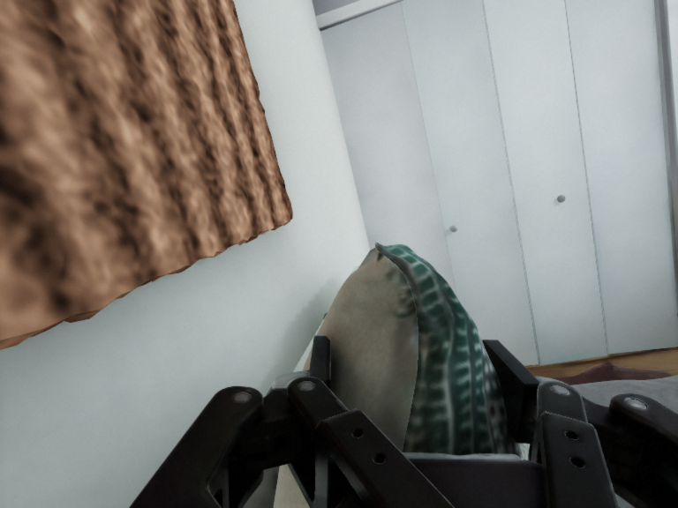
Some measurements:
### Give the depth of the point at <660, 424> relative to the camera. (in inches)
4.0

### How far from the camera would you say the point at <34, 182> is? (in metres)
0.381

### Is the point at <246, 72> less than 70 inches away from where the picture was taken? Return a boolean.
True

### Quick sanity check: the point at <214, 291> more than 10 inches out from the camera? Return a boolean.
True

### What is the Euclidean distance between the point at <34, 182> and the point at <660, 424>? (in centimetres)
49.2

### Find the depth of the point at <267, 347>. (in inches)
32.9

